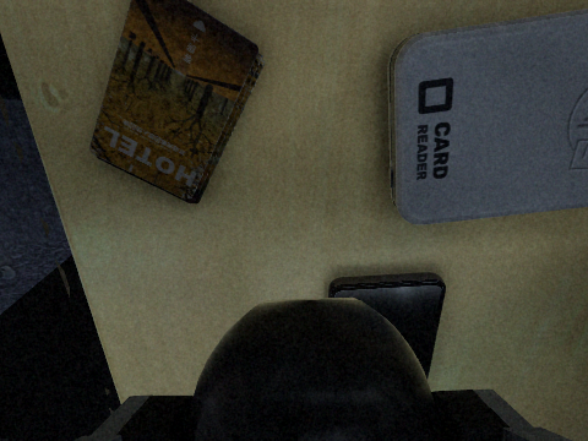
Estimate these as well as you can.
**Question:** What's the distance to the room key card at column 192, row 85 from the camera position in millimeters? Answer in JSON.
**Answer:** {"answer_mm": 154}

**Question:** The room key card at column 192, row 85 and the spot at pixel column 418, row 299: distance in millimeters? Answer in JSON.
**Answer:** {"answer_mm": 170}

**Question:** What's the z-distance of the spot at pixel column 102, row 135 from the camera in millimeters? Answer in JSON.
**Answer:** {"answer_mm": 167}

